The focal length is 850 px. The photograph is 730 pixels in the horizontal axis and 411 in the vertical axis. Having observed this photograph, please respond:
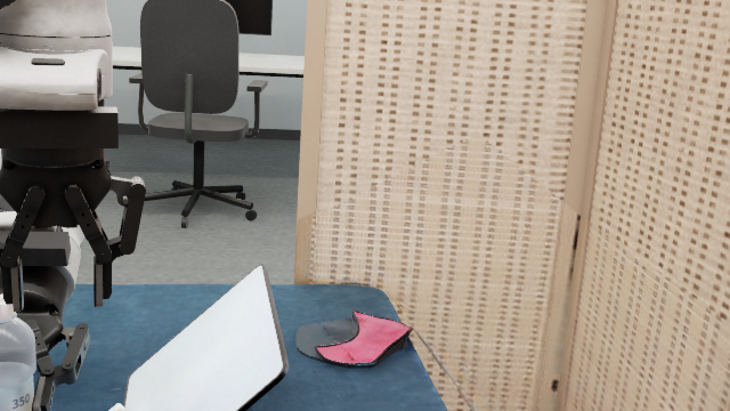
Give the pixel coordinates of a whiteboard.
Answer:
[242, 348]

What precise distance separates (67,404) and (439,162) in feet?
2.374

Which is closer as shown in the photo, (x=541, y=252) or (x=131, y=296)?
(x=131, y=296)

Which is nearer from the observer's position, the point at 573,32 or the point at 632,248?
the point at 632,248

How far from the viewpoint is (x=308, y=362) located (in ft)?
3.988

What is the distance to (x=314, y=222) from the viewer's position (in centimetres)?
149.4

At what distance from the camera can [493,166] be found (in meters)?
1.472

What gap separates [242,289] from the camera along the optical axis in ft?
3.390

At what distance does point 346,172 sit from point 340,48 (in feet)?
0.699

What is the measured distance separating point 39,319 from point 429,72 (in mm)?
791

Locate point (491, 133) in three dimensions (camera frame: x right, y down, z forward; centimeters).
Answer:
(21.6, -12.4, 145.7)

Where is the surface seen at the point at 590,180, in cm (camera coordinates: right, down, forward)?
(38.5, -4.2, 145.2)

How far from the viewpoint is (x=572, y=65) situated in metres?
1.429

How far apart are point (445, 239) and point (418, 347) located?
213mm

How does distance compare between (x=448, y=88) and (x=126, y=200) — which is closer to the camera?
(x=126, y=200)

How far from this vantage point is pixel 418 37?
1.416 m

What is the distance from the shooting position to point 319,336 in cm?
129.8

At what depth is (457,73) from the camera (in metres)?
1.431
